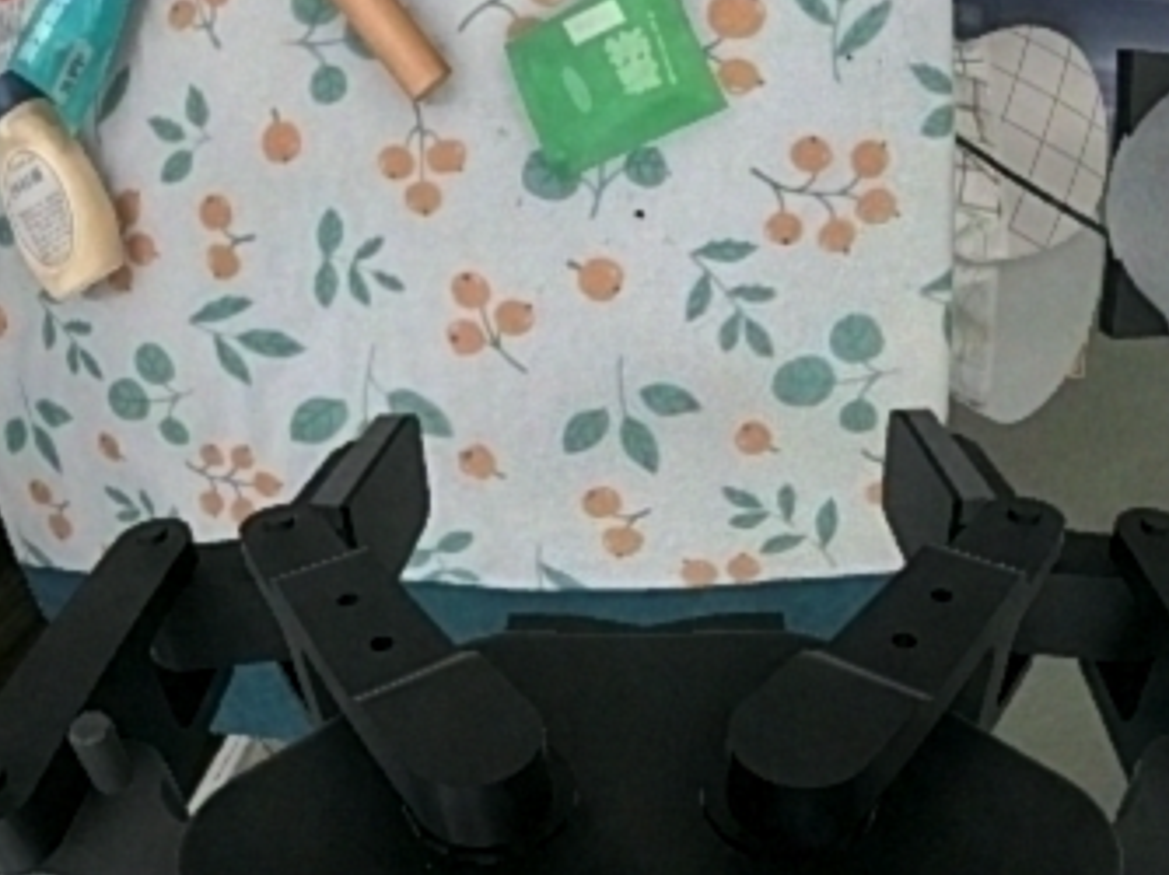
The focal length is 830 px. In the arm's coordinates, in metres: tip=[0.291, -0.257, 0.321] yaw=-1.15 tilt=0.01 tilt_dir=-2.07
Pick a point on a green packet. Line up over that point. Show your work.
Green packet: pixel (586, 117)
Spot straight below the gripper: (658, 198)
Gap right in the image: about -0.037 m
Gap up in the image: about 0.045 m
Image right, in the arm's axes = (cos(yaw), sin(yaw)) = (cos(-1.15), sin(-1.15)) = (0.408, -0.913)
Image up, in the arm's axes = (-sin(yaw), cos(yaw)) = (0.913, 0.408)
Move = gap right * image right + gap up * image up = -0.037 * (0.408, -0.913) + 0.045 * (0.913, 0.408) = (0.026, 0.052) m
Target = tip + move = (0.291, -0.257) + (0.026, 0.052) = (0.317, -0.205) m
Distance to move = sqrt(0.026^2 + 0.052^2) = 0.058 m
Lined up to begin with (within 0.02 m)? 0.058 >= 0.02, so no
